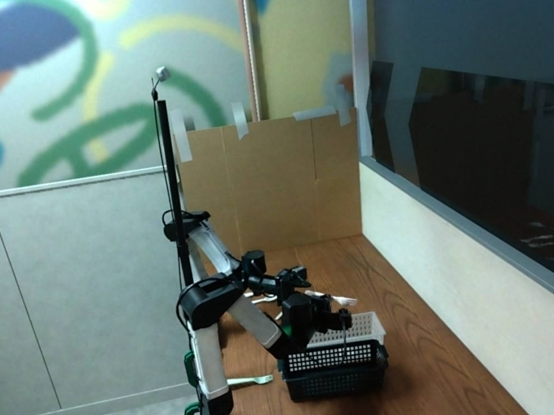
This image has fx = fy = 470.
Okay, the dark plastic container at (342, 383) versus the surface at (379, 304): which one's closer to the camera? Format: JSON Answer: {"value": "dark plastic container at (342, 383)"}
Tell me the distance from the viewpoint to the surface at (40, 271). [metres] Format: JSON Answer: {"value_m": 2.06}
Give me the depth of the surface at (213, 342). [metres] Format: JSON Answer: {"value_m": 1.07}
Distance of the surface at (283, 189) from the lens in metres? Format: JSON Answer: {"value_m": 2.12}
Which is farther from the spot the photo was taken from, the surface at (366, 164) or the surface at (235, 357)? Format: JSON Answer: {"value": "surface at (366, 164)"}
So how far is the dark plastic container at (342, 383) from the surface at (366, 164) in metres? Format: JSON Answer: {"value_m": 1.03}
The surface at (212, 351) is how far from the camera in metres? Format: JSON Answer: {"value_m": 1.07}
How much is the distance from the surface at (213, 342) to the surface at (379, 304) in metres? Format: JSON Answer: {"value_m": 0.82}
